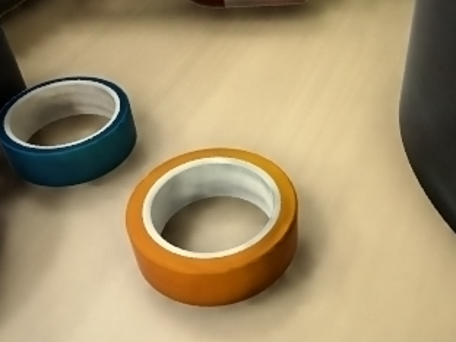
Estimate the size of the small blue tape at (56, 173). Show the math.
Physical size ≈ 3.0 cm
Edge pixels: (4, 152), (131, 110)
Size in pixels = √((131 - 4)² + (152 - 110)²) = 134 px
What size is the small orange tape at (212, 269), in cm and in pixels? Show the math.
Physical size ≈ 3.4 cm
Edge pixels: (126, 227), (298, 227)
Size in pixels = 298 - 126 = 172 px
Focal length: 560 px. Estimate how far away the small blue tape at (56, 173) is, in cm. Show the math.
Distance = focal length × physical size / size in pixels = 560 × 3.0 / 134 = 12.5 cm
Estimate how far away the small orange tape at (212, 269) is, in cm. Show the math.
Distance = focal length × physical size / size in pixels = 560 × 3.4 / 172 = 11.1 cm
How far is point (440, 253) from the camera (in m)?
0.121
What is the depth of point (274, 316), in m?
0.109
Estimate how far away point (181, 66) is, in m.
0.172
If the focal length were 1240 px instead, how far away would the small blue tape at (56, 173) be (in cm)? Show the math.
Distance = focal length × physical size / size in pixels = 1240 × 3.0 / 134 = 27.8 cm
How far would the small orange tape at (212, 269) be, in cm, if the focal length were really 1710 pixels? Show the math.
Distance = focal length × physical size / size in pixels = 1710 × 3.4 / 172 = 33.8 cm
